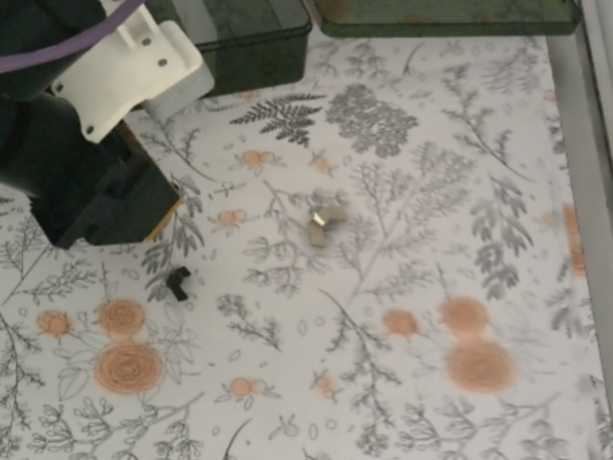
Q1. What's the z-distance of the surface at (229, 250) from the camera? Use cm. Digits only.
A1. 126

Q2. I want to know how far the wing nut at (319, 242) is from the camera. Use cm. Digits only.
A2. 126

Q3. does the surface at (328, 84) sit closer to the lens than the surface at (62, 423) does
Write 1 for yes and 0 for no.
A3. 0

